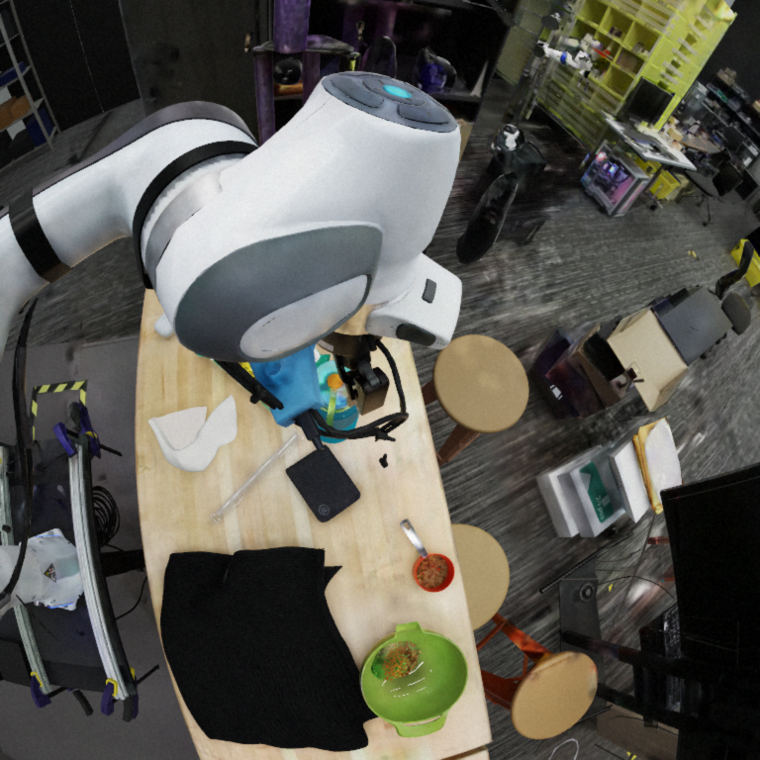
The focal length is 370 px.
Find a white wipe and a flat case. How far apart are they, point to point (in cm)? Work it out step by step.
White wipe: pixel (179, 443), depth ≈ 64.3 cm
Flat case: pixel (331, 500), depth ≈ 63.8 cm
Gap across the image ≈ 31.5 cm
Depth gap = 64.3 − 63.8 = 0.5 cm
Distance = √(gap across the image² + depth gap²) = √(31.5² + 0.5²) = 31.5 cm
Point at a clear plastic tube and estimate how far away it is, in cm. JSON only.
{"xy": [270, 463], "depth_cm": 65.2}
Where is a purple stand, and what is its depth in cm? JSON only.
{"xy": [285, 37], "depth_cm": 45.1}
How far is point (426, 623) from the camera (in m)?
0.589
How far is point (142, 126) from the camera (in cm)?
15.1
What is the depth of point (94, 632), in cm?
47.8
